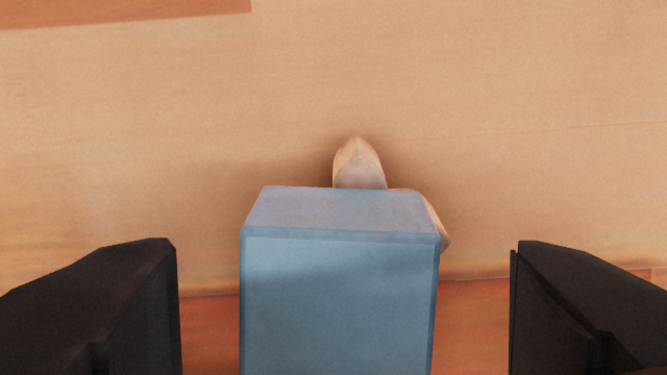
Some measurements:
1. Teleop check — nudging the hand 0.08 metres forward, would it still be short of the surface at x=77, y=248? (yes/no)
no
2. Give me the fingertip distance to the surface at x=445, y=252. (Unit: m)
0.050
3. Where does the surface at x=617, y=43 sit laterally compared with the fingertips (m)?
0.058 to the right
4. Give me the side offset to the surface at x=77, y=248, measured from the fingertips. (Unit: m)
0.059 to the left
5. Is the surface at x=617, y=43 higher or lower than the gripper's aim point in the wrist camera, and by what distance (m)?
0.041 up
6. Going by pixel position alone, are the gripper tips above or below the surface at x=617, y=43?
below
